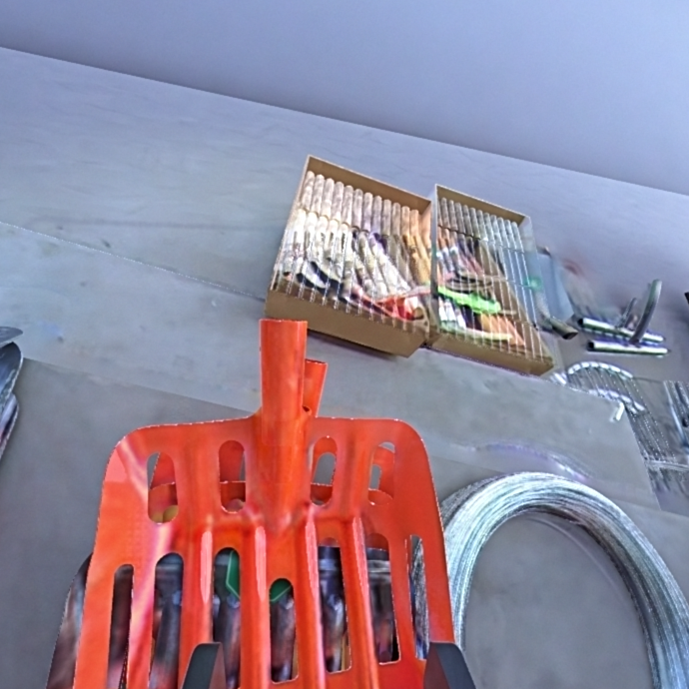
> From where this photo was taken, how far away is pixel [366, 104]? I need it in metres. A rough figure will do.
approximately 1.61 m
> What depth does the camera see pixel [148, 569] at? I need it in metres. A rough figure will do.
approximately 0.21 m
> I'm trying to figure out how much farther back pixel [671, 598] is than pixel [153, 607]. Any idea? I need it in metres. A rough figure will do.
approximately 0.22 m
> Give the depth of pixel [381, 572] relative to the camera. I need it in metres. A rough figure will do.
approximately 0.29 m
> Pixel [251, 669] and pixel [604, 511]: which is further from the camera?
pixel [604, 511]
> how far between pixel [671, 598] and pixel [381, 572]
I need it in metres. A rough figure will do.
approximately 0.44 m
